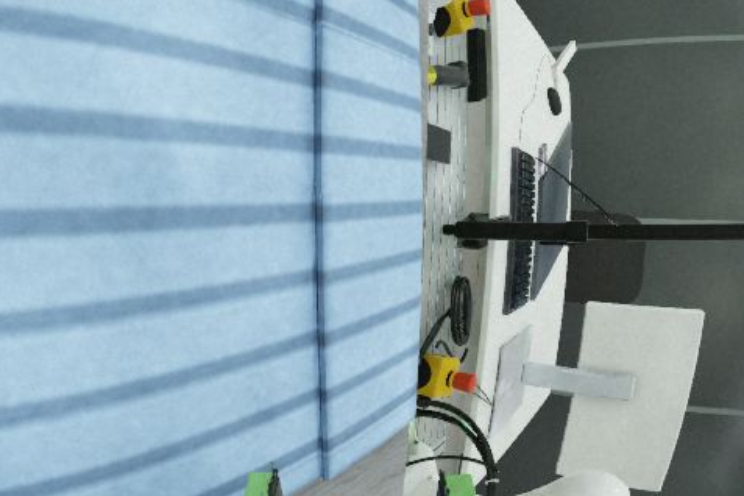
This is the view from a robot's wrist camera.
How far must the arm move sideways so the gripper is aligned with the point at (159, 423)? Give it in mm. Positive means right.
-64

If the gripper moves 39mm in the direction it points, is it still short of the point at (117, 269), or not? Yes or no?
no

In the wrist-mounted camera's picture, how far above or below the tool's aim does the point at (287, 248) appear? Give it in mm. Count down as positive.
-50

